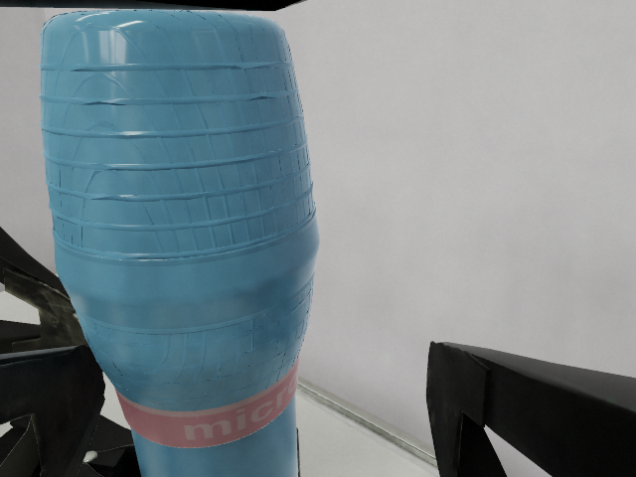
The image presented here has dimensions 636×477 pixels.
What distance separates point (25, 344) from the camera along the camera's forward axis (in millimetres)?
160

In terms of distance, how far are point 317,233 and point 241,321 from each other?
2.2cm

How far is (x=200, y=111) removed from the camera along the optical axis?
0.061 meters

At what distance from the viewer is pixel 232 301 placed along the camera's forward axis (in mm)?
69

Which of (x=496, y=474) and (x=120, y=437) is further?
(x=120, y=437)

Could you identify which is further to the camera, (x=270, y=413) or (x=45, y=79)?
(x=270, y=413)

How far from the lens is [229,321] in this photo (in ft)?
0.233

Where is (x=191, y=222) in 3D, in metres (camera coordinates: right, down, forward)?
(-0.017, -0.002, 0.064)

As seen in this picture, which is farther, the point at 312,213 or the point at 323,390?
the point at 323,390

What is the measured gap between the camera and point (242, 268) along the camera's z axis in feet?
0.225

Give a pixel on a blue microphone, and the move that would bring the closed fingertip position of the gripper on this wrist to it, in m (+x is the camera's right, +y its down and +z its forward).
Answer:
(229, 294), offset (-0.002, -0.022, -0.034)

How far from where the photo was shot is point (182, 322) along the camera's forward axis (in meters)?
0.069

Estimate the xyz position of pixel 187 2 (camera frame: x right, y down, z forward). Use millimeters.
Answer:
(-5, -9, 17)

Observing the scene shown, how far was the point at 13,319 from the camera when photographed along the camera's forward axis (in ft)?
2.151

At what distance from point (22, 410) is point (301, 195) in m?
0.057

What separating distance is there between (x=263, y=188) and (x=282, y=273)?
0.014 m

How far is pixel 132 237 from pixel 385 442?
0.454m

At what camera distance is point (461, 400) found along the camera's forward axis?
77mm
